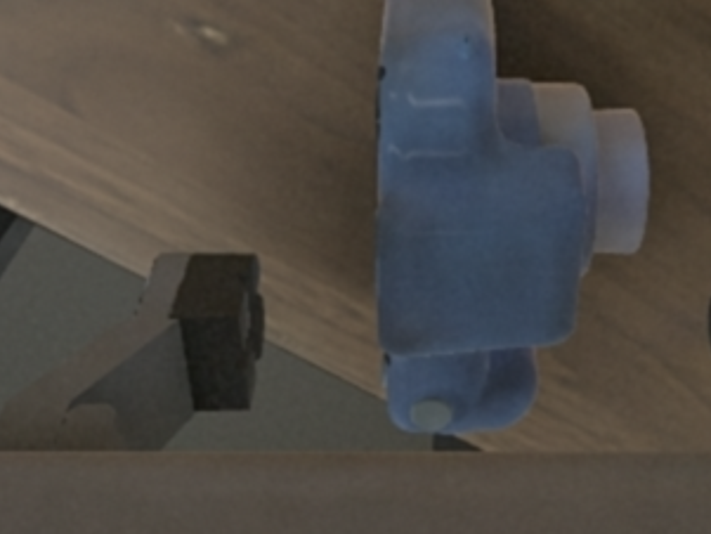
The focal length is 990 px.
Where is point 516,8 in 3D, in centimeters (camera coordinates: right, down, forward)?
(3.1, -5.0, 18.6)

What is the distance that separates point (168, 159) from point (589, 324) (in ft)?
0.340

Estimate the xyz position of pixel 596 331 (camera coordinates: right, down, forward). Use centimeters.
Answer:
(5.7, 1.5, 23.3)

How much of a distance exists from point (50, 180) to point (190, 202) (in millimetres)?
31

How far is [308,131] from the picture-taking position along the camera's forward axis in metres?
0.208

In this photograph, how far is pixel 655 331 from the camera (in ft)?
0.759

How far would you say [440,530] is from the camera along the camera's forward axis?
0.097 m

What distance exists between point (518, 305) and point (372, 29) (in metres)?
0.069

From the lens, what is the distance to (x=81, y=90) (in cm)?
20.8

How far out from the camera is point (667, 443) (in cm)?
25.3

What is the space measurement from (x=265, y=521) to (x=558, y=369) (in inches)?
6.04

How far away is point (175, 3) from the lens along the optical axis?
193mm

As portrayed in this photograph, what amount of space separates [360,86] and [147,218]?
60 mm

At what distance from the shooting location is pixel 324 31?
0.193 meters

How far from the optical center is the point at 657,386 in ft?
0.792

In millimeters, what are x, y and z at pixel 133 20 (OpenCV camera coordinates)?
(-44, -49, 196)

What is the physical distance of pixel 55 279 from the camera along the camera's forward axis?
1392 mm
